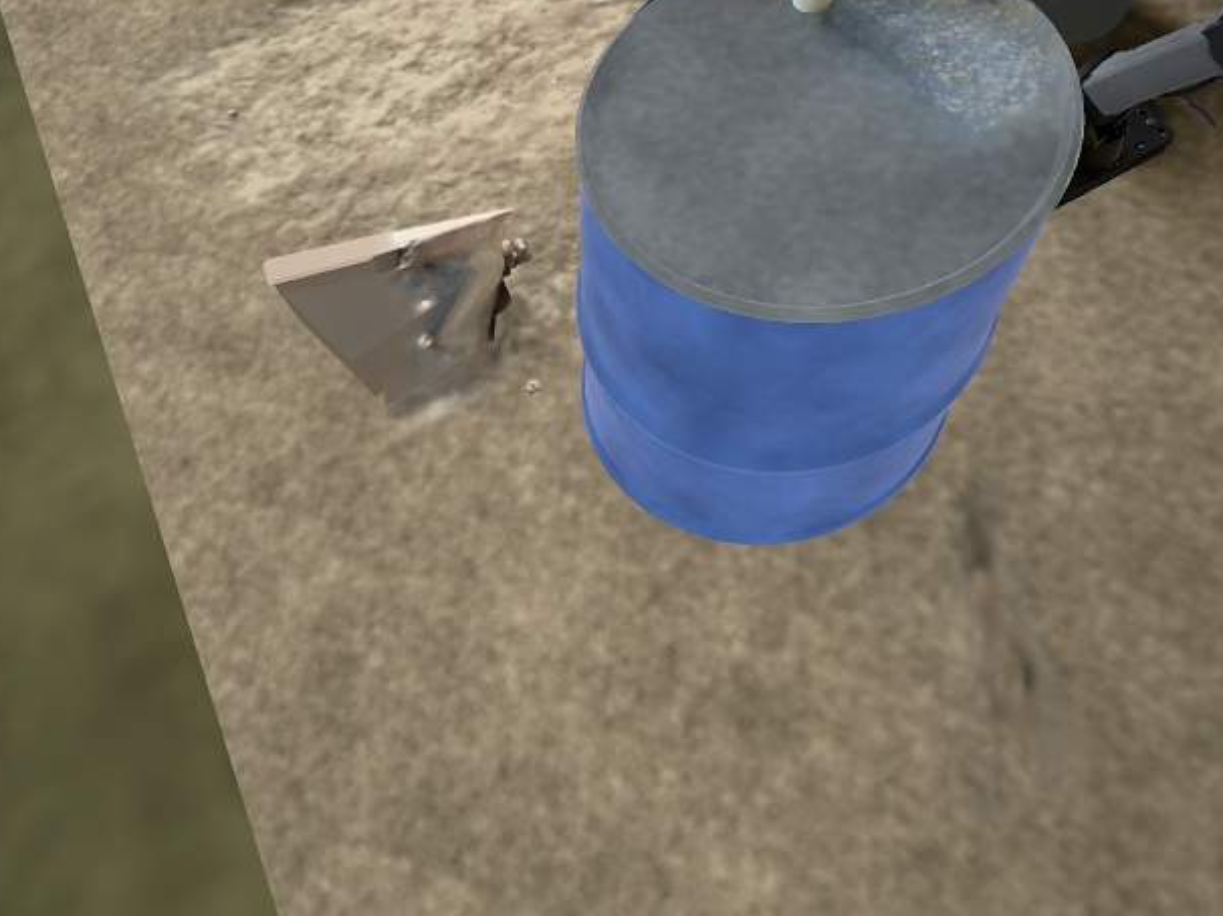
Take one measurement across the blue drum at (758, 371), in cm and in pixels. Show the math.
Actual span ~ 39.7 cm
Edge pixels: (583, 357), (964, 389)
Apparent span = sqrt((964 - 583)**2 + (389 - 357)**2) = 382 px
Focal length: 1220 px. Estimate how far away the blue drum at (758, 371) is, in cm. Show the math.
Depth = focal length * actual span / apparent span = 1220 * 39.7 / 382 = 126.8 cm
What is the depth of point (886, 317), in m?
1.01
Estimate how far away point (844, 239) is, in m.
1.05
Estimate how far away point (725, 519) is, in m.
1.41
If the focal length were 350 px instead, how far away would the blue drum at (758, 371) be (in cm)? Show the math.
Depth = focal length * actual span / apparent span = 350 * 39.7 / 382 = 36.4 cm
